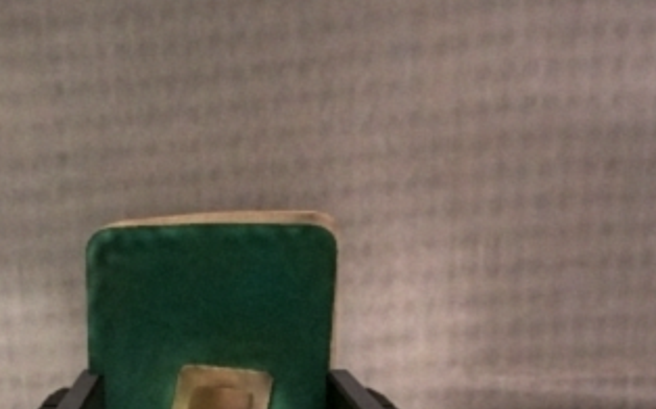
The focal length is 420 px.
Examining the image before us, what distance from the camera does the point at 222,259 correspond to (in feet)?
0.335

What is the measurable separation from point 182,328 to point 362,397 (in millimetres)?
45

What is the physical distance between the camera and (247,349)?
10.4 centimetres

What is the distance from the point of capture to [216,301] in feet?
0.333

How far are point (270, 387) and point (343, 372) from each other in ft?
0.064

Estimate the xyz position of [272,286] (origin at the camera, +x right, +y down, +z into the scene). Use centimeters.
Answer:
(-1.6, 2.4, 10.6)

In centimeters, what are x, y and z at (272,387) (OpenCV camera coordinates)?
(-1.6, 5.1, 10.7)

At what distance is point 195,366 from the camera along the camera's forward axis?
10.1 centimetres

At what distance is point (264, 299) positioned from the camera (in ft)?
0.346

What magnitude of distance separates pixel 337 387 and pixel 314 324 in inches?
0.63

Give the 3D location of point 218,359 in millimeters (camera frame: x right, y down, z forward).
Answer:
(-29, 43, 101)

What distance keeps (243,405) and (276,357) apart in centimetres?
2.0

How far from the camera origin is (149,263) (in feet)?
0.315

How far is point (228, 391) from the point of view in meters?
0.109

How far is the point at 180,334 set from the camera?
98 mm

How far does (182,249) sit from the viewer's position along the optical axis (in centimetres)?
9.9
